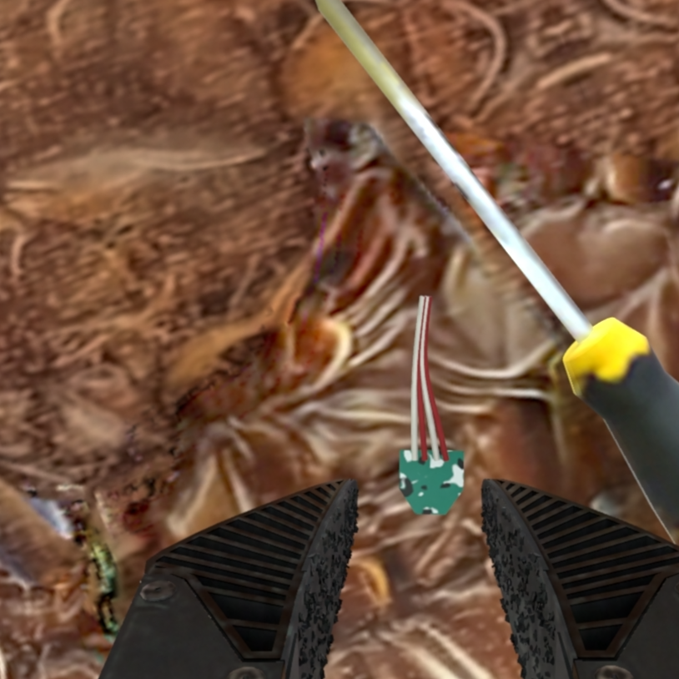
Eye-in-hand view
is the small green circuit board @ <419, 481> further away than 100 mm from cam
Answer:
yep
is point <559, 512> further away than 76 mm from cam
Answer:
yep
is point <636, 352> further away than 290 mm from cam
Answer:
nope
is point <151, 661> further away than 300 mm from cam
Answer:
nope
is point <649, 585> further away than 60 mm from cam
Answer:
yep
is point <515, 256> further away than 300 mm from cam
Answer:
nope
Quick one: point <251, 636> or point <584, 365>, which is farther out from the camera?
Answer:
point <584, 365>
